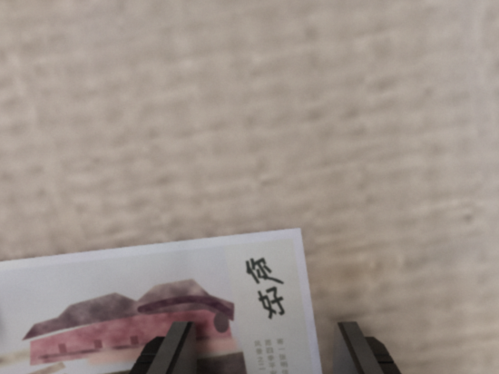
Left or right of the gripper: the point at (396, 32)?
right
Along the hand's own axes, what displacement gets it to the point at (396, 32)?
0.042 meters right, 0.103 meters up and 0.013 meters forward
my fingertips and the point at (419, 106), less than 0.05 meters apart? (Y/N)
N
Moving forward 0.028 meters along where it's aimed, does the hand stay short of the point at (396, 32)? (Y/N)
N
